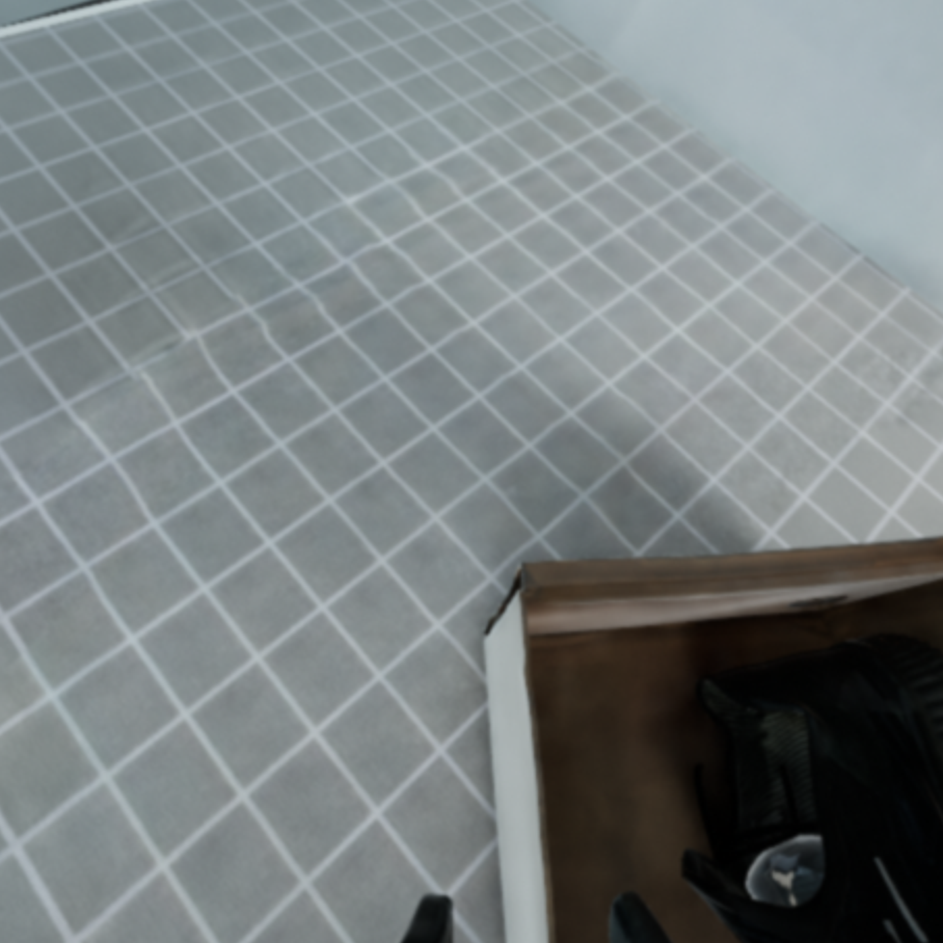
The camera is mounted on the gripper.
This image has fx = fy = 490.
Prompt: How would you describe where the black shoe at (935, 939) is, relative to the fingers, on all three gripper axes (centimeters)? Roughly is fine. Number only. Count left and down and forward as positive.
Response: [-14, 6, 6]

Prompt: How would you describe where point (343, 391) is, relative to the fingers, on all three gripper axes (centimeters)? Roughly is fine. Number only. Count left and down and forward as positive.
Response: [11, -16, 21]

